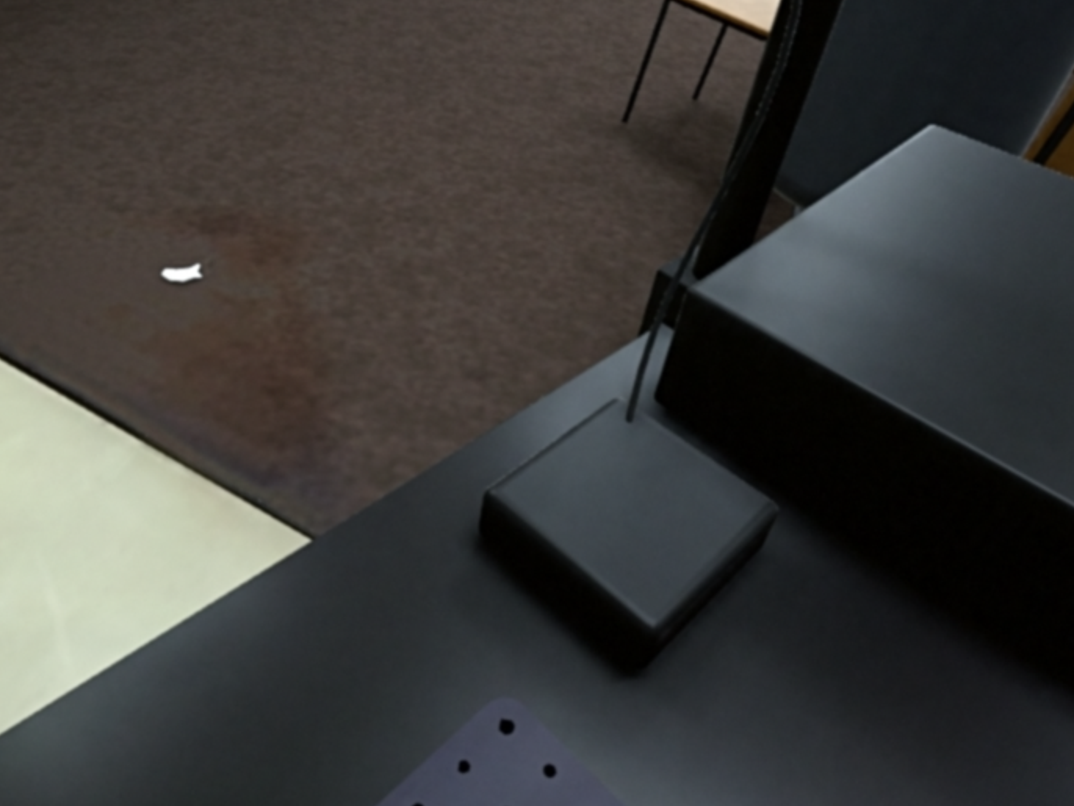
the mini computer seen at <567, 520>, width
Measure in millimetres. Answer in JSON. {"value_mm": 114}
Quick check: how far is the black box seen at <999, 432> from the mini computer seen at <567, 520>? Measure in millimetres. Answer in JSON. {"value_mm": 214}
